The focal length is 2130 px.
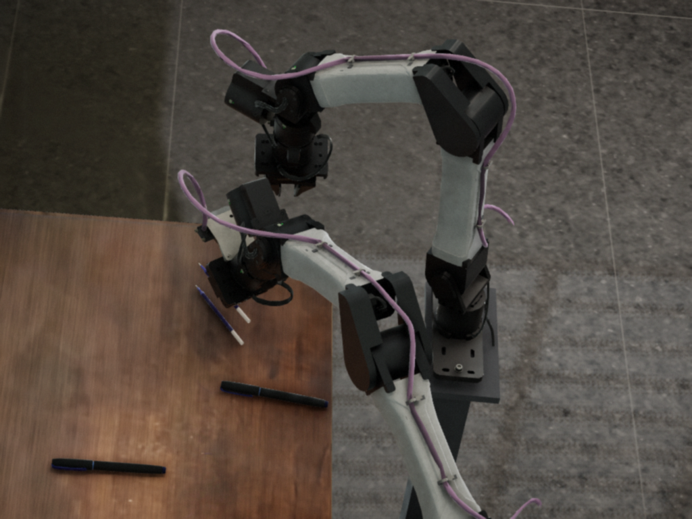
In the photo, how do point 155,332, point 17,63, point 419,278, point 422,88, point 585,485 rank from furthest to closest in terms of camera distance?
point 17,63, point 419,278, point 585,485, point 155,332, point 422,88

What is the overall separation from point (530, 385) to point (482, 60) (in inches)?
36.73

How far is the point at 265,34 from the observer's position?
4.620 m

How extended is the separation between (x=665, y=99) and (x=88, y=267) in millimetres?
1924

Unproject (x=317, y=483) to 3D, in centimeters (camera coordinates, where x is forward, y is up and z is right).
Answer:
(282.9, -29.8, -3.8)

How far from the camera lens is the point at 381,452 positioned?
12.598ft

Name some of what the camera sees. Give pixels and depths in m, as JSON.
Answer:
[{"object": "black pen barrel", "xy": [144, 467], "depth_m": 2.800}, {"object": "black pen cap", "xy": [78, 463], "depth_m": 2.792}]

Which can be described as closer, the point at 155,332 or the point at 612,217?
the point at 155,332

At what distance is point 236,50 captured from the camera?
4.571 meters

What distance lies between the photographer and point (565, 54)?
15.376 feet

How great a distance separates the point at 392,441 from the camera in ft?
12.665

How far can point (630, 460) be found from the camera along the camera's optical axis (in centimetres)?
389.3

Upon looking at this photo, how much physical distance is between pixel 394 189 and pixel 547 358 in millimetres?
517

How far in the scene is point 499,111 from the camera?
2741 millimetres

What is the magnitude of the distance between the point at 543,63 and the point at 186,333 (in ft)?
6.135

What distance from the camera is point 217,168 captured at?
4.308m

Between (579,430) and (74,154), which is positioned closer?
(579,430)

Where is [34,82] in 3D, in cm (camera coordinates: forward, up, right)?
(442.8, 36.9, -64.8)
